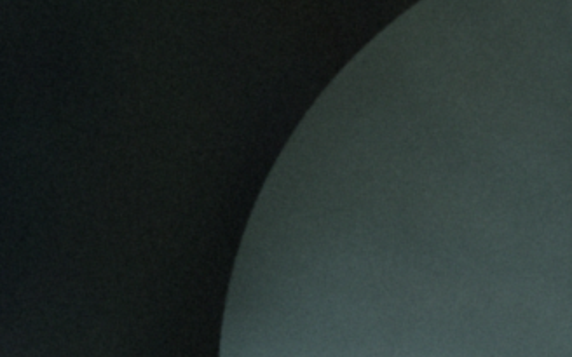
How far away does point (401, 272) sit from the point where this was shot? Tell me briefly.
Somewhere near 150 cm.
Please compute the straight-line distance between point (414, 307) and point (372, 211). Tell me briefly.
About 12 cm, straight-line.
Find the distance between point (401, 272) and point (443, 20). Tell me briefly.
Close to 31 cm.
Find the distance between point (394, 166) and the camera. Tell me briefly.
155 cm.
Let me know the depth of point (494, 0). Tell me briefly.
159 cm, roughly.
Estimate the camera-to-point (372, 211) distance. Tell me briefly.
I'd say 154 cm.
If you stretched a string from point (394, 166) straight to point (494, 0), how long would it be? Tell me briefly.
I get 23 cm.
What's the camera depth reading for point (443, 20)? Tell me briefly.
I'd estimate 161 cm.
